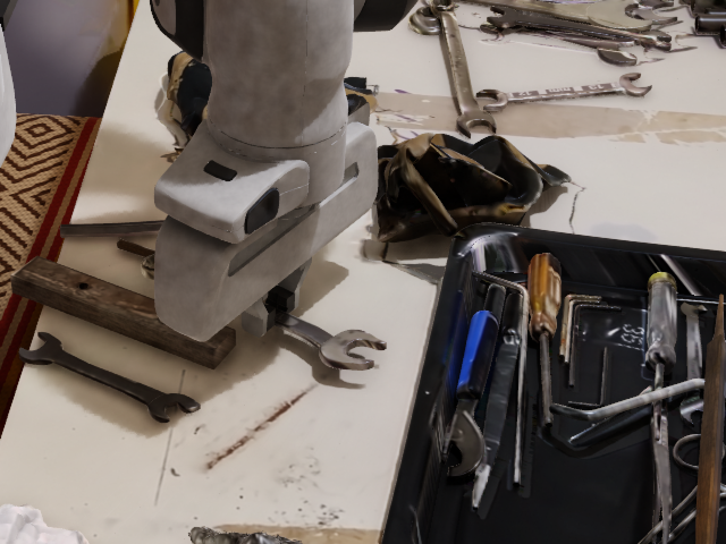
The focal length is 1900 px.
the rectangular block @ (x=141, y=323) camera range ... 127 centimeters
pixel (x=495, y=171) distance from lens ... 139 centimeters
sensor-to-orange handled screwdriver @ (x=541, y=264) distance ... 131 centimeters
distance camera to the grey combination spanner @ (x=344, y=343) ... 125 centimeters
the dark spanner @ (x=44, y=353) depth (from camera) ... 126 centimeters
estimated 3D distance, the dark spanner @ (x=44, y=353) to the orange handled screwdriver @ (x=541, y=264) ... 34 centimeters
